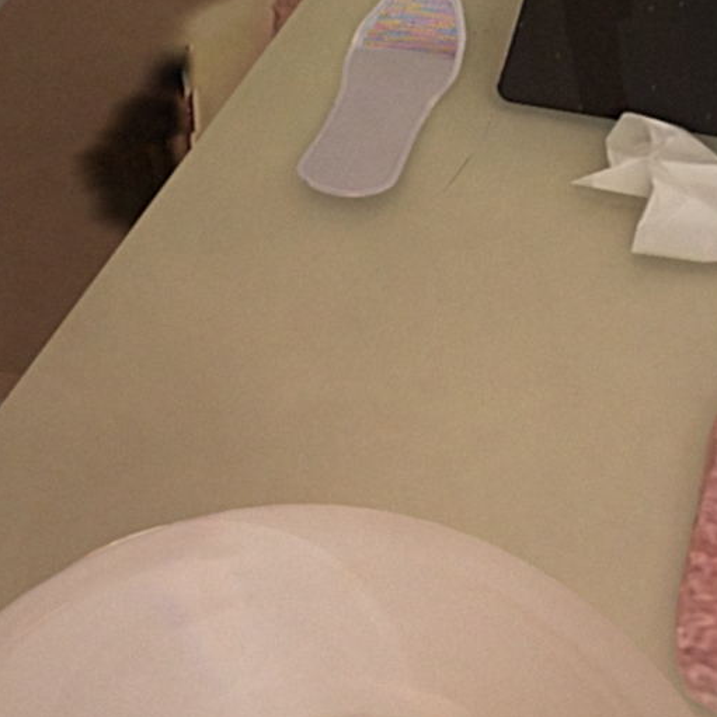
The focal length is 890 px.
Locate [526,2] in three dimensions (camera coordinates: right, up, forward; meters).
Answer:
(0.110, 0.230, 0.595)

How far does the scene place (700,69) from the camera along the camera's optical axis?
1.843 feet

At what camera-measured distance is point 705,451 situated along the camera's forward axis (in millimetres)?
416

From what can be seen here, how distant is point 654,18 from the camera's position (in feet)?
1.875

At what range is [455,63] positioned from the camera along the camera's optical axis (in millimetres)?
625

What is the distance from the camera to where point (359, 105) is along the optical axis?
23.54 inches

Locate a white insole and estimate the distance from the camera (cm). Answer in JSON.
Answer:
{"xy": [383, 65], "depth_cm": 62.8}

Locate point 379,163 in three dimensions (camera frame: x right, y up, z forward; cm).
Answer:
(1.4, 11.7, 55.1)

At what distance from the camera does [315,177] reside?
1.759ft

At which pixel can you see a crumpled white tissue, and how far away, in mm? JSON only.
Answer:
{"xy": [686, 195], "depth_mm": 499}

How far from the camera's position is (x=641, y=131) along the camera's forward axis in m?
0.548

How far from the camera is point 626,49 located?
22.64 inches
